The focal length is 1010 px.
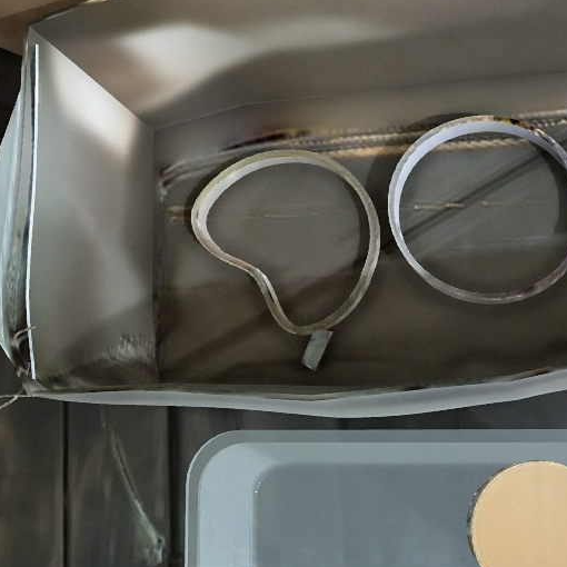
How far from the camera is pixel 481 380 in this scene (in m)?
0.320

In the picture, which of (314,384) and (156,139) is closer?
(314,384)

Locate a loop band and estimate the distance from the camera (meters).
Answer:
(311,356), 0.449 meters

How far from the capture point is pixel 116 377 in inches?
16.79

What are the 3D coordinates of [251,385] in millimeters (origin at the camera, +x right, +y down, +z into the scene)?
(-14, 46, 457)

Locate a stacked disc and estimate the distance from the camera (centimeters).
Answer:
(525, 525), 33.8 centimeters

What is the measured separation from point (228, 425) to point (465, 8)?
0.210 m

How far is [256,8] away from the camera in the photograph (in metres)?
0.376

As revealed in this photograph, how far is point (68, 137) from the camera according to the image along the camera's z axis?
0.398m

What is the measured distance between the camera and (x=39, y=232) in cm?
37.8

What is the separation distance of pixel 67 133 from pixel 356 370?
0.162 meters

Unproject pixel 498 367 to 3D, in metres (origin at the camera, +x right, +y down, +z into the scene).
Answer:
(0.094, 0.037, 0.439)

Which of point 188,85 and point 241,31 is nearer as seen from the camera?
point 241,31

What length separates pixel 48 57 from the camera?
38.4 centimetres

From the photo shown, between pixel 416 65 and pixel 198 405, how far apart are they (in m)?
0.176

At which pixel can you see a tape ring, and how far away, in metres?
[459, 126], 0.441 metres

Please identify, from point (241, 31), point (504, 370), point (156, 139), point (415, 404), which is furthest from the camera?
point (156, 139)

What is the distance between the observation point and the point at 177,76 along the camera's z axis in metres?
0.434

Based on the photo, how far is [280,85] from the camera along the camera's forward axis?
0.455 metres

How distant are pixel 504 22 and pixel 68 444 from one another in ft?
0.894
